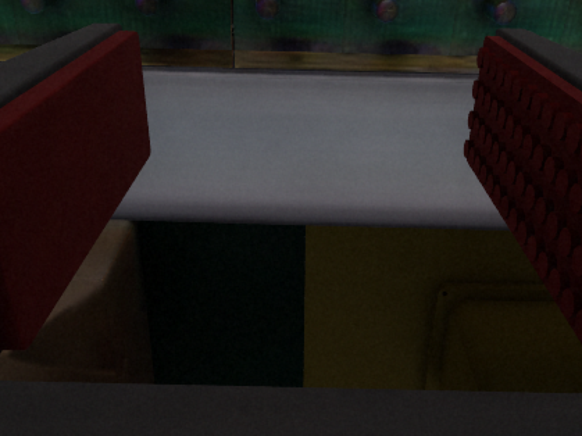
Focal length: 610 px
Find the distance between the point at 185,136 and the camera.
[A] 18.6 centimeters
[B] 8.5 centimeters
A
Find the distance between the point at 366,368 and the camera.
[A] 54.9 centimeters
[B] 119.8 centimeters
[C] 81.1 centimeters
C
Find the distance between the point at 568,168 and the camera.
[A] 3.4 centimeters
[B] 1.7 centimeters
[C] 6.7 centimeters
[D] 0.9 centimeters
C
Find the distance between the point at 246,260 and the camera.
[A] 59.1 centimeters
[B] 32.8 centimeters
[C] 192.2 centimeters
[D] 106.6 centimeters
D
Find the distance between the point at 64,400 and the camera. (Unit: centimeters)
2.4 centimeters
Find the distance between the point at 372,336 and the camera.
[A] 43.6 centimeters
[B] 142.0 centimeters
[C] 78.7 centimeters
C
